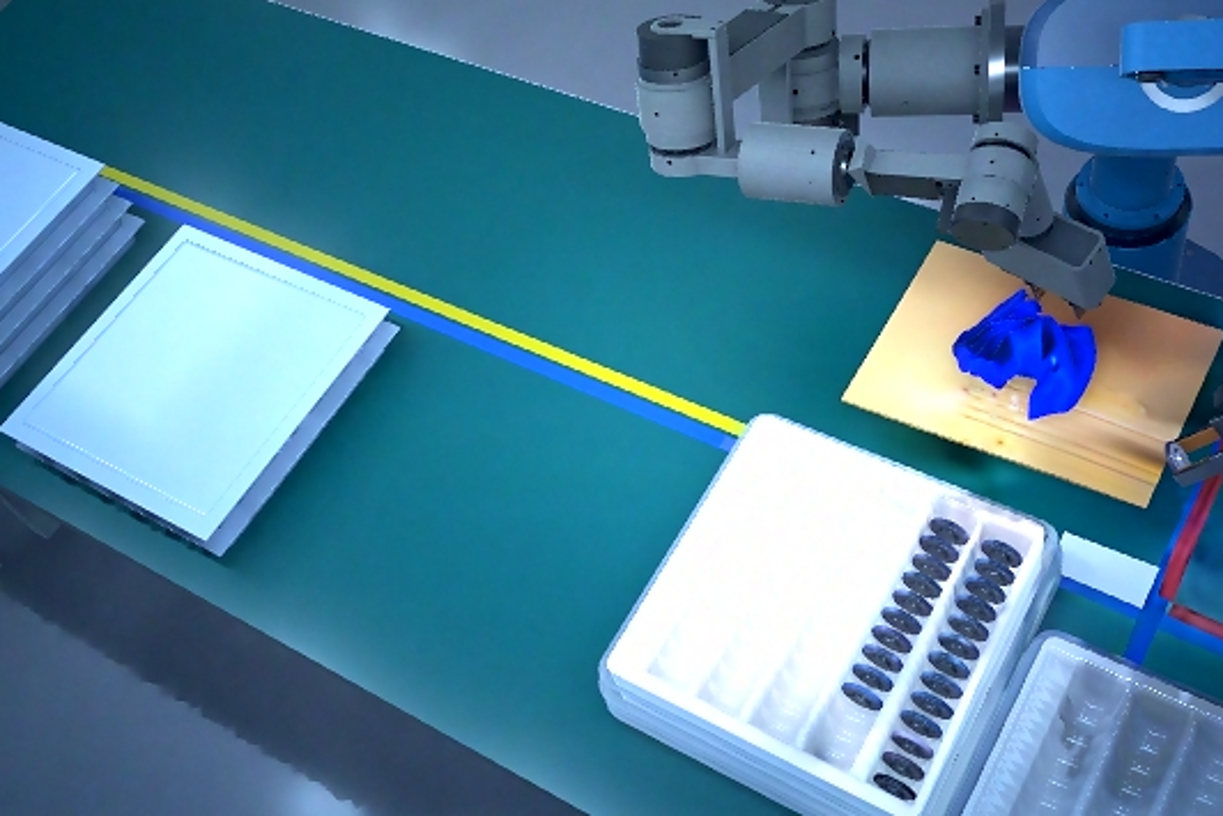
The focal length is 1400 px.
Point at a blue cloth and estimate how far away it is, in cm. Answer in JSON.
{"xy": [1072, 366], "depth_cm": 154.3}
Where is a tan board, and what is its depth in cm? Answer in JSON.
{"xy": [1127, 449], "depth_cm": 151.0}
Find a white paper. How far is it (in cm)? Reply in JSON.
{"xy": [1100, 562], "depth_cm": 144.5}
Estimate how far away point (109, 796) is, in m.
2.34
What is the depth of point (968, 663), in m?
1.33
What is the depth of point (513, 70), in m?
3.16
